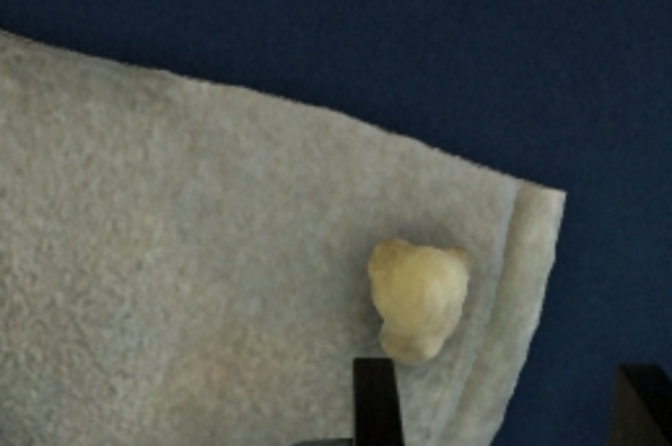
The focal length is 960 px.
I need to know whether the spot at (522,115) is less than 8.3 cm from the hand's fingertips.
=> yes
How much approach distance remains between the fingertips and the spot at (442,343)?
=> ~3.5 cm
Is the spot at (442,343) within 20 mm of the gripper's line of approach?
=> yes
